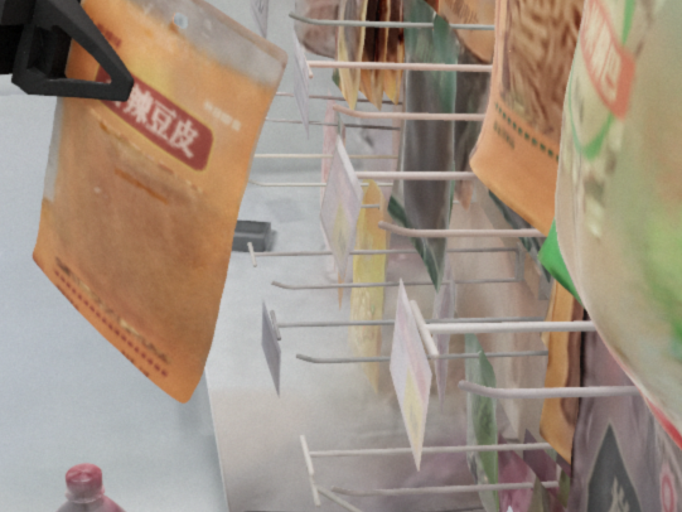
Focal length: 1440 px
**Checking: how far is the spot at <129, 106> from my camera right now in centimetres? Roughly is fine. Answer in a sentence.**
The spot at <129, 106> lies at roughly 86 centimetres from the camera.

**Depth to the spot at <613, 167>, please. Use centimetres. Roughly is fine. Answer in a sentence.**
The distance between the lens and the spot at <613, 167> is 47 centimetres.

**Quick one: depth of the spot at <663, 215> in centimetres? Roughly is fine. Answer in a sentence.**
From the viewpoint of this photo, the spot at <663, 215> is 45 centimetres away.

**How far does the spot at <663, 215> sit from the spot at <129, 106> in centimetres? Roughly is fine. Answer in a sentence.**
distance from the spot at <129, 106> to the spot at <663, 215> is roughly 47 centimetres

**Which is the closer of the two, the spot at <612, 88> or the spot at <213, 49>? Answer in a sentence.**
Of the spot at <612, 88> and the spot at <213, 49>, the camera is closer to the spot at <612, 88>.

